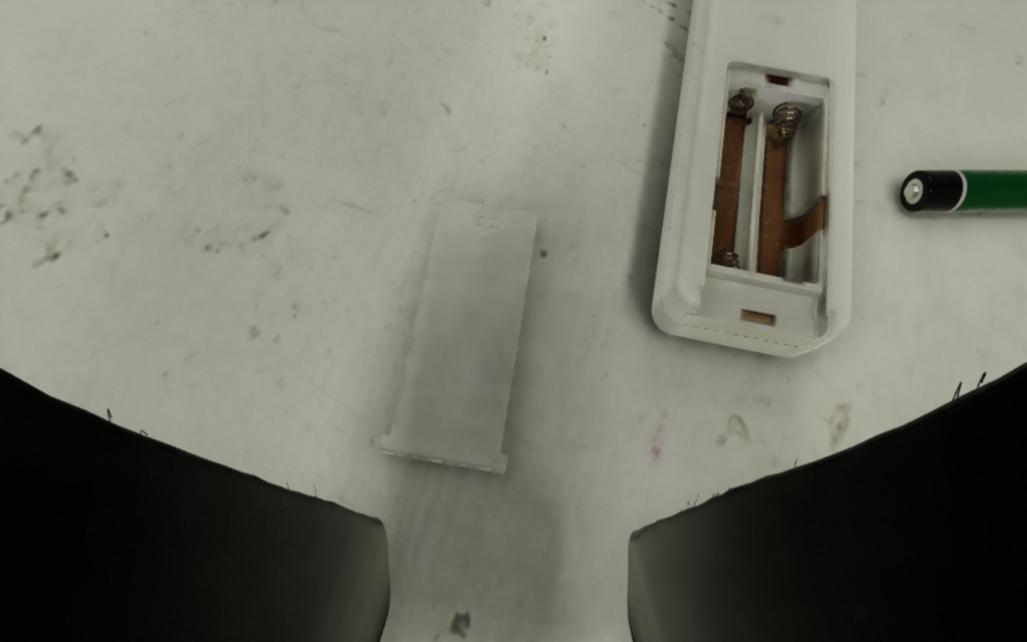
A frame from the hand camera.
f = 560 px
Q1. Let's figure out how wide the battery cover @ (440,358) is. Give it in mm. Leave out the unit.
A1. 24

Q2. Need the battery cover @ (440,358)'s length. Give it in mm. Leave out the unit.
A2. 62

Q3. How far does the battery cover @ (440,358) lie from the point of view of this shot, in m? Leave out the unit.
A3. 0.125

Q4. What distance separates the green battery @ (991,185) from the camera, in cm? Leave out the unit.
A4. 13.5

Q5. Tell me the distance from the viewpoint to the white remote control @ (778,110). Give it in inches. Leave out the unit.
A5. 5.2

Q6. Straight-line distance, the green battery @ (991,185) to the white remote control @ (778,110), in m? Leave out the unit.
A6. 0.055

